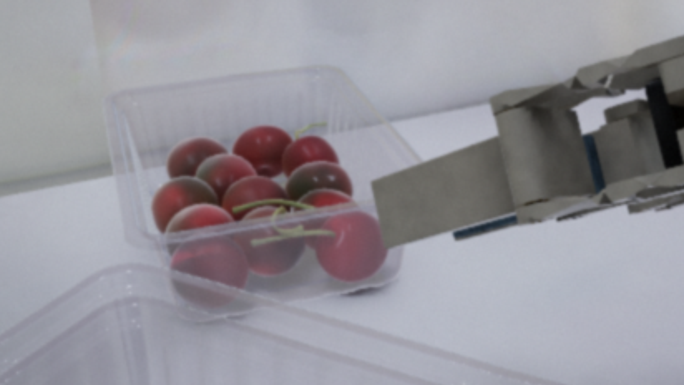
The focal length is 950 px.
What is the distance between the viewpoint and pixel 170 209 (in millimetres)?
431

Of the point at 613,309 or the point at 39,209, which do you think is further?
the point at 39,209

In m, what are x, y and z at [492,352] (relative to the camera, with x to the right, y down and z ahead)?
(0.058, 0.062, 0.363)

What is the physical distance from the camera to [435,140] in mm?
548

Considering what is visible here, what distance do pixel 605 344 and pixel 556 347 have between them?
19mm

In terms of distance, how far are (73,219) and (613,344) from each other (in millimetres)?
269

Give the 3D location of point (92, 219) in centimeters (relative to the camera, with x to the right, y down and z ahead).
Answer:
(-12.3, 1.3, 47.9)

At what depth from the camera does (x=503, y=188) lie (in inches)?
9.58

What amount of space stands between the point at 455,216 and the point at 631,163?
5.4 cm

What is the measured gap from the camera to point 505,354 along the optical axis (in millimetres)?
361

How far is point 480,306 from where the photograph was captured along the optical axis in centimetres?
39.2

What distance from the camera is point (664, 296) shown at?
39.1cm

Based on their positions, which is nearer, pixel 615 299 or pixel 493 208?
pixel 493 208

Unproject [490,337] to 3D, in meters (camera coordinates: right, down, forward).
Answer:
(0.059, 0.058, 0.372)

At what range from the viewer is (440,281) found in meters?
0.411

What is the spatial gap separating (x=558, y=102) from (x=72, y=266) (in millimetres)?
278

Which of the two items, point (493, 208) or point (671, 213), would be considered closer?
point (493, 208)

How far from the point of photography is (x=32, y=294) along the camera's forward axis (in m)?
0.419

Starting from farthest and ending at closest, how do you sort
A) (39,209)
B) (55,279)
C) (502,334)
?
(39,209) → (55,279) → (502,334)

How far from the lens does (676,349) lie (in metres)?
0.358

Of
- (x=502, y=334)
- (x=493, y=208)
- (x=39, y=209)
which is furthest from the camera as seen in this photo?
(x=39, y=209)

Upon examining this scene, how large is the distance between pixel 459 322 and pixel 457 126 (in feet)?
0.675

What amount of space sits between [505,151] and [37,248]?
300mm
